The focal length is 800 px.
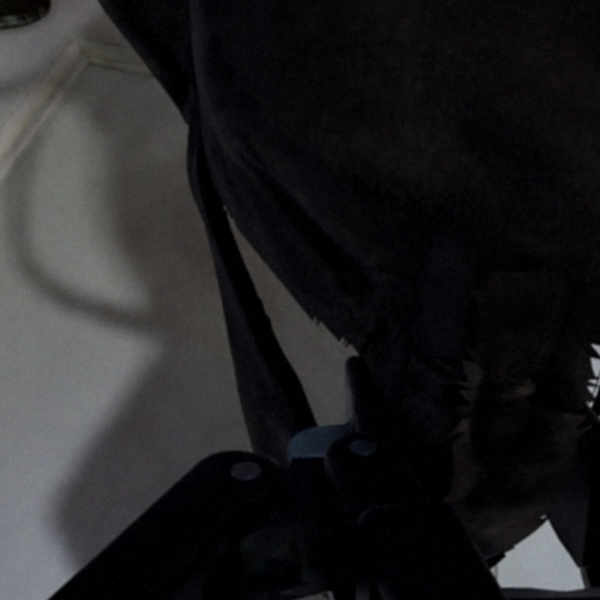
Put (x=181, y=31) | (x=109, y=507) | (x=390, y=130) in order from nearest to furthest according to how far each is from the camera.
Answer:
(x=390, y=130) < (x=181, y=31) < (x=109, y=507)

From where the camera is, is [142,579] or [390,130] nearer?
[142,579]

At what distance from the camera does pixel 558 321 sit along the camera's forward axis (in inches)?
4.73

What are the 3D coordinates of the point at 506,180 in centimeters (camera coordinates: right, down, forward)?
(3.0, -1.7, 11.6)

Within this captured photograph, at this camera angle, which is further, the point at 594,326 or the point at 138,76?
the point at 138,76

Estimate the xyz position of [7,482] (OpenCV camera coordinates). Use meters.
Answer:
(-0.114, 0.071, 0.308)

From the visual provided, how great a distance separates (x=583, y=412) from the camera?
12.5 centimetres

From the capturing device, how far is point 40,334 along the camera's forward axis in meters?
0.363

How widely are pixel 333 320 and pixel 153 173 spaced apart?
0.339 meters

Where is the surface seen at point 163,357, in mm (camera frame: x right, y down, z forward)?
(-62, 26, 361)

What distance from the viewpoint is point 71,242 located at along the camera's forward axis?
1.340 ft

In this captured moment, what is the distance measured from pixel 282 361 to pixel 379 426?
0.049m

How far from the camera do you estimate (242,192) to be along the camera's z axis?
0.439 ft

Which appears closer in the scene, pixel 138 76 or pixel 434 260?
pixel 434 260

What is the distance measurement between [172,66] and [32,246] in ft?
0.653

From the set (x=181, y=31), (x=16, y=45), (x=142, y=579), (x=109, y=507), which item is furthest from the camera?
(x=16, y=45)

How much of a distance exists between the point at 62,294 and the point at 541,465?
11.77 inches

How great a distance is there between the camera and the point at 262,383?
18.3 centimetres

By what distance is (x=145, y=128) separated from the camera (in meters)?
0.487

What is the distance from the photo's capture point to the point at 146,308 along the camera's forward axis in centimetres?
38.2

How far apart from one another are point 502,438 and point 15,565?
22.2 centimetres

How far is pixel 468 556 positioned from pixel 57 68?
19.06 inches

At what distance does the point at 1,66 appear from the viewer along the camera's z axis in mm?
497
